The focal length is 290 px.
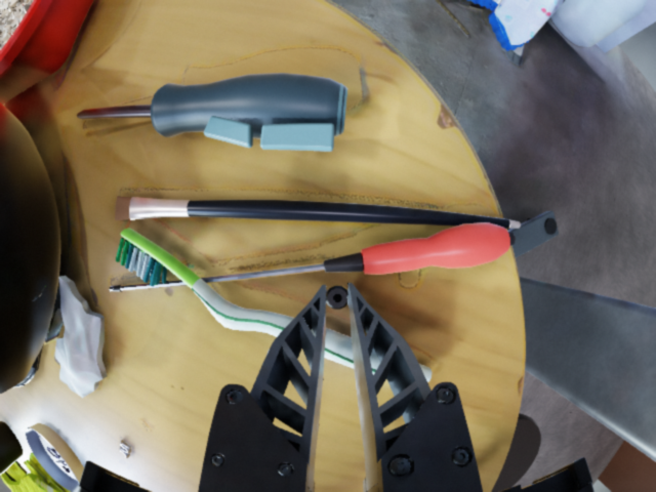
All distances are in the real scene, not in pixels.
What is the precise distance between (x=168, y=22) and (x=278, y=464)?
0.823 ft

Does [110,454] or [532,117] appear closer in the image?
[110,454]

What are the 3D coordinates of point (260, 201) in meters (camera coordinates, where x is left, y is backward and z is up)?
(0.033, -0.136, 0.022)

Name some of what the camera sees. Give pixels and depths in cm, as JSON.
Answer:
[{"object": "red screwdriver", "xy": [395, 256], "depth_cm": 12.9}, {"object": "white crumpled tissue", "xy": [83, 349], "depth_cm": 13.5}, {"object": "black paintbrush", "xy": [206, 210], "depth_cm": 13.5}]

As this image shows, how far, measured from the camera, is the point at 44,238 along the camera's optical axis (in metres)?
0.116

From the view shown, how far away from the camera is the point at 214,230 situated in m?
0.146

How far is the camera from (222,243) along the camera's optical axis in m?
0.146

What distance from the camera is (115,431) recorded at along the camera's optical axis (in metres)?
0.151

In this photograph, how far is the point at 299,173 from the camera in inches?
5.71

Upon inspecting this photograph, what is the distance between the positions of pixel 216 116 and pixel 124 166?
82 mm

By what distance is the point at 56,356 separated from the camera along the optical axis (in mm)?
137

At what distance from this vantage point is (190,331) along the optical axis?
148 mm

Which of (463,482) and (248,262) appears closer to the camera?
(463,482)

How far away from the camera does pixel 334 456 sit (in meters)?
0.152

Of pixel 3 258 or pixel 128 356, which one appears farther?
pixel 128 356

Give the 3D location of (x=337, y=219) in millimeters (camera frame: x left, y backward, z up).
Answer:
(-5, -138, 13)

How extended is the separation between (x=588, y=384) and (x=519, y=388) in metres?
0.133

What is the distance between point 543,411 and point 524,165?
3.719 ft
